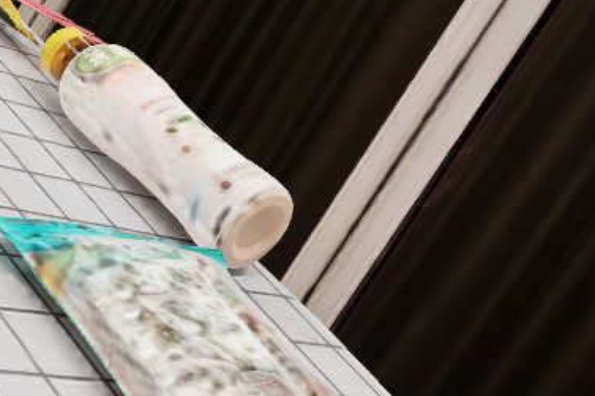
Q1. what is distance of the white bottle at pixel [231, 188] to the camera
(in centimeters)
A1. 81.9 cm

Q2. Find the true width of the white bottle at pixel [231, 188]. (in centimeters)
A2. 5.5 cm

